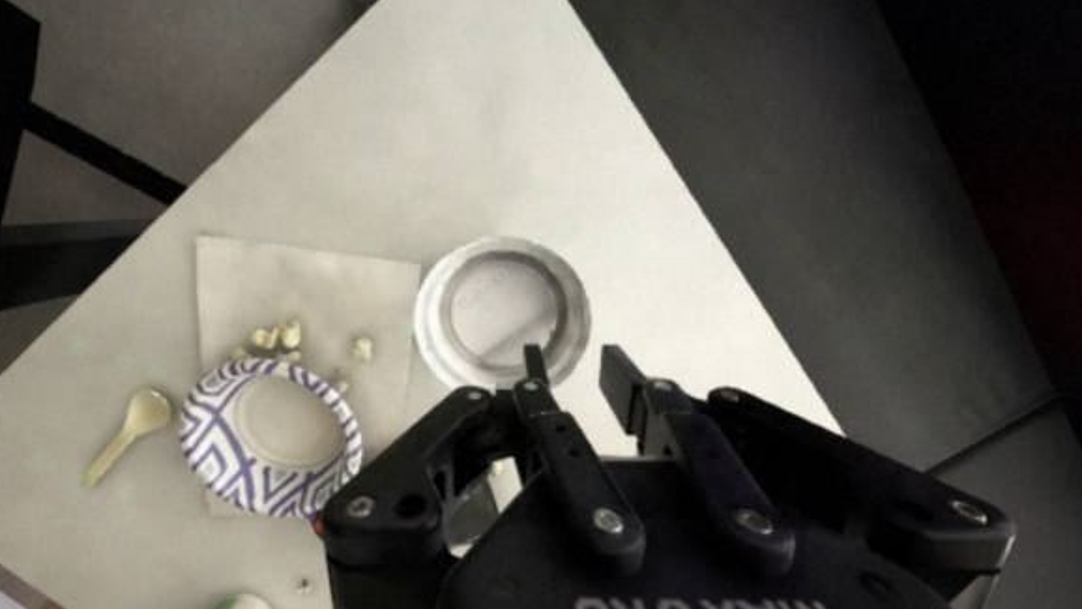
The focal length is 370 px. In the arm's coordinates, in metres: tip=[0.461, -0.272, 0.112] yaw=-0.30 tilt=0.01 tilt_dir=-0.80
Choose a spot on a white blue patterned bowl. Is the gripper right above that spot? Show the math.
White blue patterned bowl: at (249, 422)
Where the gripper would land: (553, 330)
Gap right in the image ≈ -0.261 m
Gap up in the image ≈ -0.129 m
Image right, in the arm's axes = (cos(yaw), sin(yaw)) = (cos(-0.30), sin(-0.30)) = (0.955, -0.296)
Image up, in the arm's axes = (-sin(yaw), cos(yaw)) = (0.296, 0.955)
Move = gap right × image right + gap up × image up = -0.261 × (0.955, -0.296) + (-0.129) × (0.296, 0.955) = (-0.287, -0.046) m
Goal = tip + move = (0.461, -0.272) + (-0.287, -0.046) = (0.174, -0.318) m
Distance to move = √((-0.287)² + (-0.046)²) = 0.291 m
Lined up (within 0.02 m)? 0.291 ≥ 0.02, so no
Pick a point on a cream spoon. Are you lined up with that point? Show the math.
Cream spoon: at (154, 411)
Where the gripper would land: (553, 330)
Gap right in the image ≈ -0.347 m
Gap up in the image ≈ -0.117 m
Image right, in the arm's axes = (cos(yaw), sin(yaw)) = (cos(-0.30), sin(-0.30)) = (0.955, -0.296)
Image up, in the arm's axes = (-sin(yaw), cos(yaw)) = (0.296, 0.955)
Move = gap right × image right + gap up × image up = -0.347 × (0.955, -0.296) + (-0.117) × (0.296, 0.955) = (-0.366, -0.009) m
Goal = tip + move = (0.461, -0.272) + (-0.366, -0.009) = (0.095, -0.281) m
Distance to move = √((-0.366)² + (-0.009)²) = 0.366 m
Lined up (within 0.02 m)? 0.366 ≥ 0.02, so no
